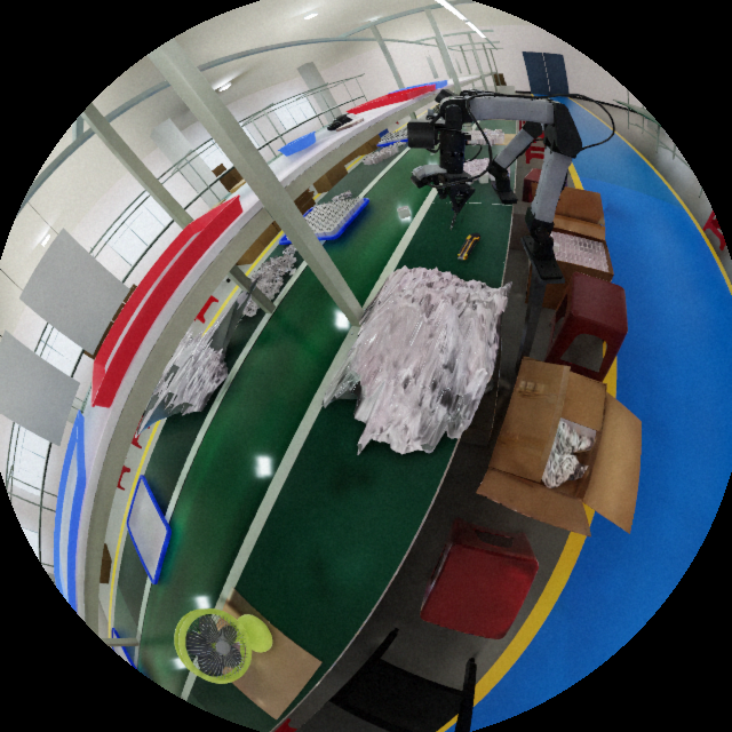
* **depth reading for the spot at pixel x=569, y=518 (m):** 0.520
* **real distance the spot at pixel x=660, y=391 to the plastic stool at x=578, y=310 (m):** 0.874
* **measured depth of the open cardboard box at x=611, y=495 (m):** 0.551
